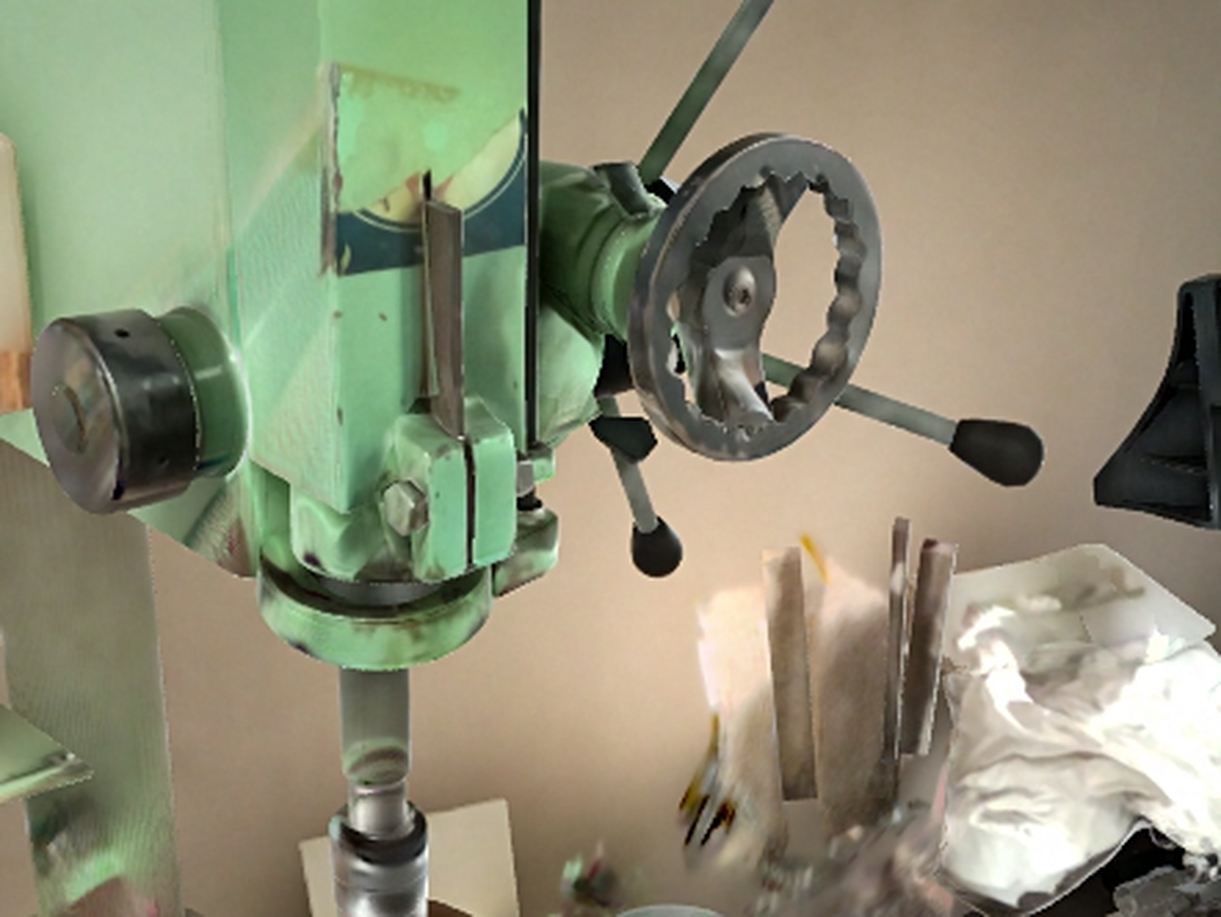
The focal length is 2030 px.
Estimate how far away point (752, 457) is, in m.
0.864
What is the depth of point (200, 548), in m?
0.908
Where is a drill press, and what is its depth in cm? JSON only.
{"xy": [404, 631], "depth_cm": 85.4}
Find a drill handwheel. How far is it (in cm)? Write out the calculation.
Location: (722, 252)
Opposite edges: (702, 455), (806, 141)
Size in the image = sqrt((806 - 702)^2 + (455 - 141)^2) = 331 px
True size ≈ 13.3 cm
Distance = focal length * true size / size in the image = 2030 * 13.3 / 331 = 81.6 cm
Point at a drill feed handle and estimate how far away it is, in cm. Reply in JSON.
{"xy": [995, 459], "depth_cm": 95.5}
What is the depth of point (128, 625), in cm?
118.9
